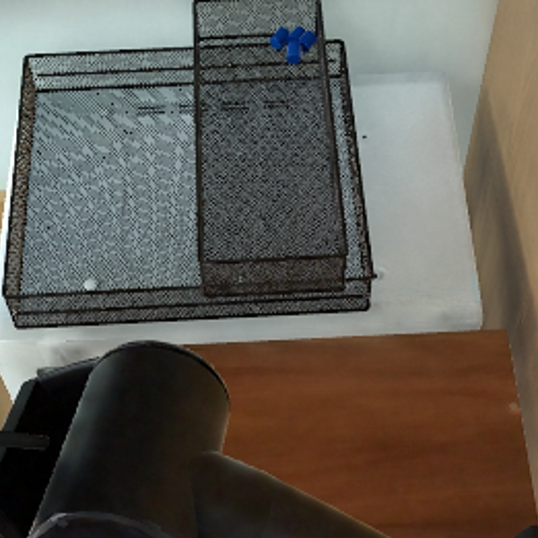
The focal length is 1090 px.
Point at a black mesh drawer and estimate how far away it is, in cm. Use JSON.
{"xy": [297, 242], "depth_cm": 89.6}
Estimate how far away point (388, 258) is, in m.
0.95
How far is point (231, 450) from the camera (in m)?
0.81
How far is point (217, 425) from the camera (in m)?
0.54
